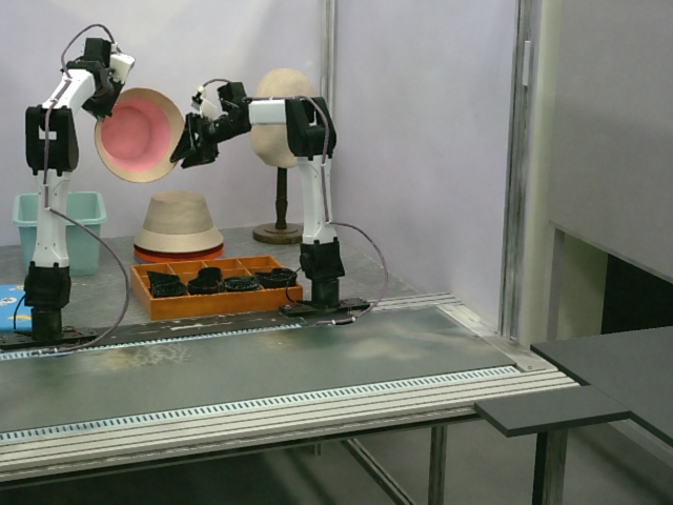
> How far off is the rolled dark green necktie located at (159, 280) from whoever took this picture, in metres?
2.75 m
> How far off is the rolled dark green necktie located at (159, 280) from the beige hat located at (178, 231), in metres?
0.33 m
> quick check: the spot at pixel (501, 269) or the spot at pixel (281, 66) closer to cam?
the spot at pixel (501, 269)
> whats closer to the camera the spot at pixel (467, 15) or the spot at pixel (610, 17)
the spot at pixel (467, 15)
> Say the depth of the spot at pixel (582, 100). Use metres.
3.63 m
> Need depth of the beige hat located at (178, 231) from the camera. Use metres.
3.06 m
